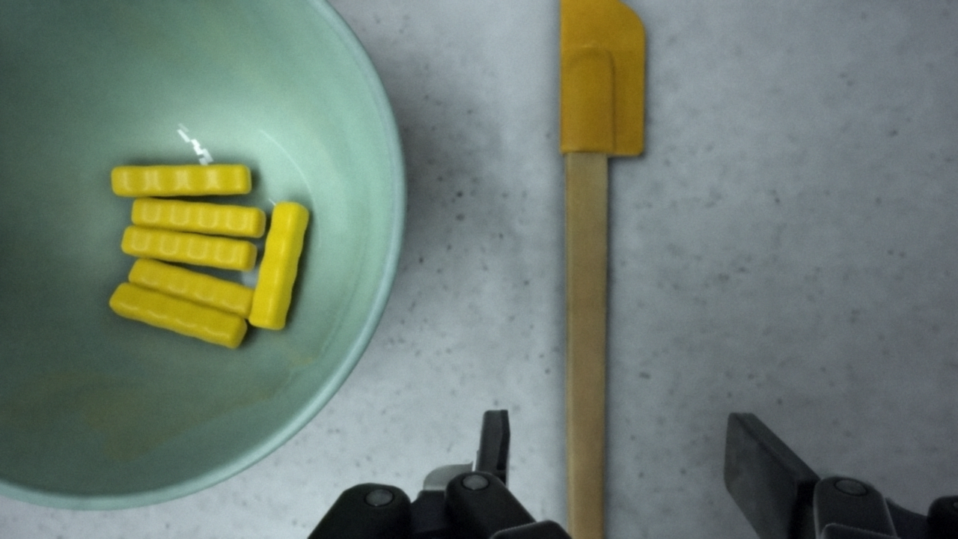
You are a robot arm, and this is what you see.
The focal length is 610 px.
What is the forward (approach-axis) distance from the jaw tips to the spatula at (605, 124)? Reply in plain English. -> 96 mm forward.
To aim at pixel (269, 197), where should the TCP go, across and up or down? Reply in plain English. -> Jog 127 mm left and 59 mm up.
Are the gripper fingertips closer than 200 mm to pixel (444, 155)? True or false? -> True
